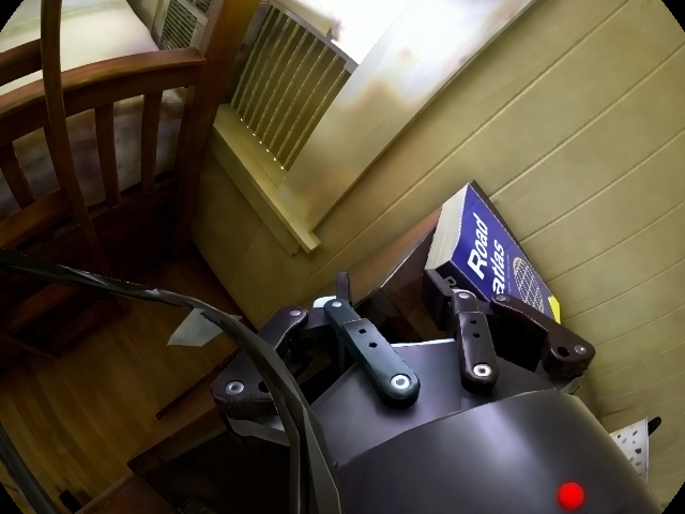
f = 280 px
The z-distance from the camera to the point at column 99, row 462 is 0.549 m.
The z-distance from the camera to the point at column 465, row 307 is 0.113 m.
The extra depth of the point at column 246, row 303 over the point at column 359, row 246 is 0.499 m.
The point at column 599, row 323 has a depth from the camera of 0.318 m.
